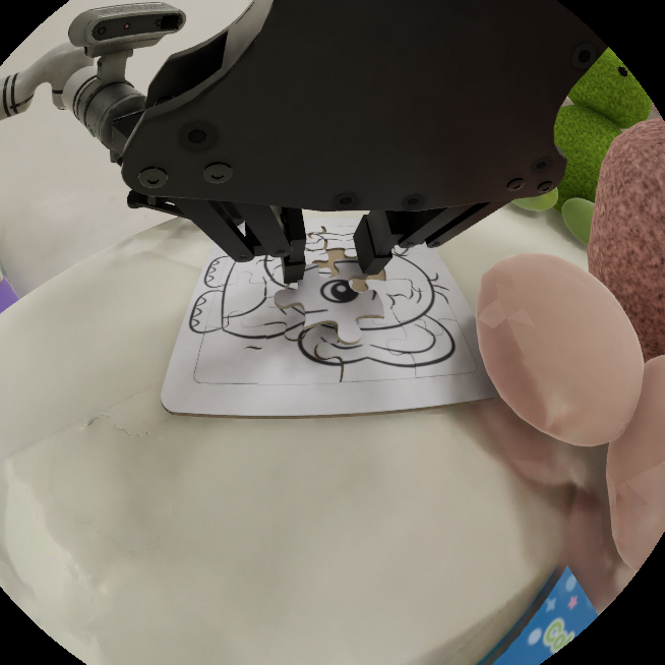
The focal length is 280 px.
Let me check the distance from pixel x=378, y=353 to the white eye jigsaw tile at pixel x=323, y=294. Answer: 3.1 centimetres.
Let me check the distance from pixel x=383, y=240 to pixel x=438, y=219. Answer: 2.0 centimetres.
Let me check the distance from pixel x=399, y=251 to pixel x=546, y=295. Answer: 9.1 centimetres.
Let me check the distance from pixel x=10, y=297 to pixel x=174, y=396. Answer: 153.5 centimetres.
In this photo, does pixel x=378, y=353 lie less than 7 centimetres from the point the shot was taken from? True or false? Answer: False.
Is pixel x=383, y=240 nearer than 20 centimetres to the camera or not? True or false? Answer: True.
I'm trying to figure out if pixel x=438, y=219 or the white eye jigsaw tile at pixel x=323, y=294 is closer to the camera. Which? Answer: Pixel x=438, y=219.
